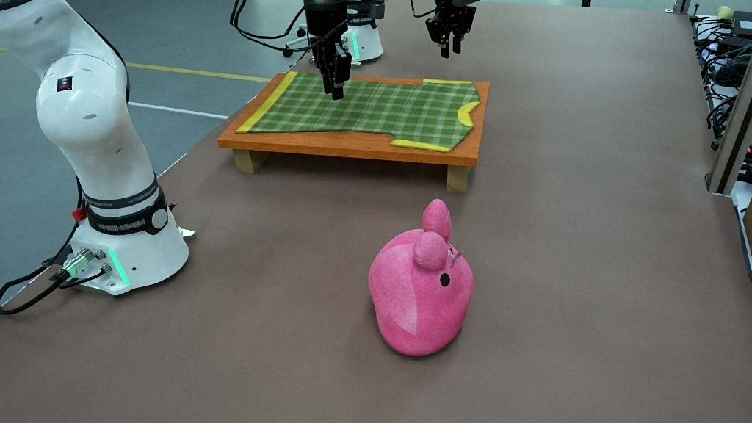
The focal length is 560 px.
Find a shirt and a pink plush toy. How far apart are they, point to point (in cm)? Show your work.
Shirt: pixel (387, 111), depth ≈ 125.6 cm
Pink plush toy: pixel (416, 291), depth ≈ 78.1 cm
Difference across the image ≈ 33.8 cm
Depth difference = 125.6 - 78.1 = 47.5 cm
Distance = sqrt(difference across the image^2 + depth difference^2) = sqrt(33.8^2 + 47.5^2) = 58.3 cm
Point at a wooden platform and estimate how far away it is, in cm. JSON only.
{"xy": [345, 142], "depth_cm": 116.6}
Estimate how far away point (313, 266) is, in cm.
101.0
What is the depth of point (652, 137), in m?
1.307
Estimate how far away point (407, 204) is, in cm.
114.7
